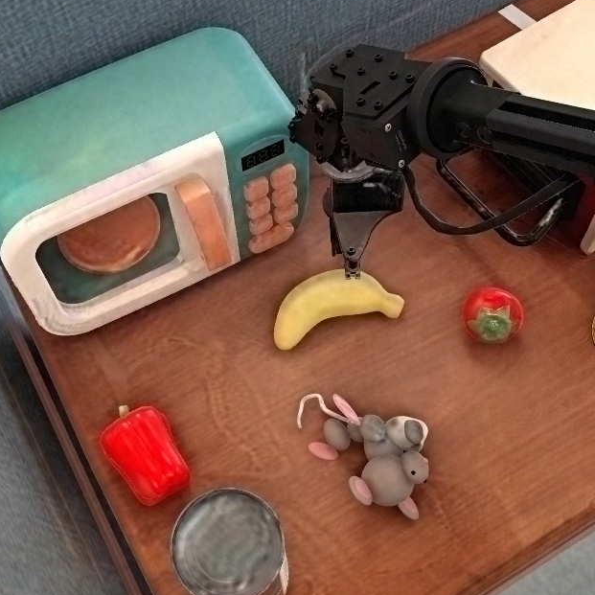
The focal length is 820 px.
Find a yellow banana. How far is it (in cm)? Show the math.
Location: (304, 311)
Endpoints: (275, 319), (383, 288)
Apparent size = √((383 − 275)² + (319 − 288)²) = 112 px
Real size ≈ 8.1 cm
Depth = focal length × real size / apparent size = 820 × 8.1 / 112 = 59.3 cm
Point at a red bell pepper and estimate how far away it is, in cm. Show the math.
Location: (151, 452)
Endpoints: (118, 407), (169, 494)
Apparent size = √((169 − 118)² + (494 − 407)²) = 101 px
Real size ≈ 6.7 cm
Depth = focal length × real size / apparent size = 820 × 6.7 / 101 = 54.4 cm
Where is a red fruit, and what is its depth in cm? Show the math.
Location: (483, 307)
Endpoints: (462, 315), (523, 315)
Apparent size = 523 − 462 = 61 px
Real size ≈ 4.0 cm
Depth = focal length × real size / apparent size = 820 × 4.0 / 61 = 53.8 cm
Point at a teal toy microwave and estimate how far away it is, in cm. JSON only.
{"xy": [185, 154], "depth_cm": 50.9}
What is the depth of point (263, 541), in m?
0.45
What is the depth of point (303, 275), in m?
0.63
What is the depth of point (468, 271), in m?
0.61
